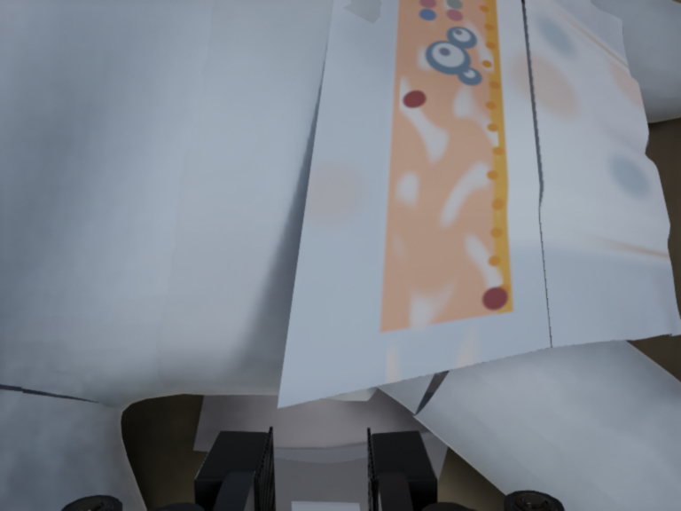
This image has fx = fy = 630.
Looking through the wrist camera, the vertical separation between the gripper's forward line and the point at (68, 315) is 11 mm up.
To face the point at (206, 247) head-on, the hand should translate 32 mm left and 29 mm up.
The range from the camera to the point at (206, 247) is 166 mm.
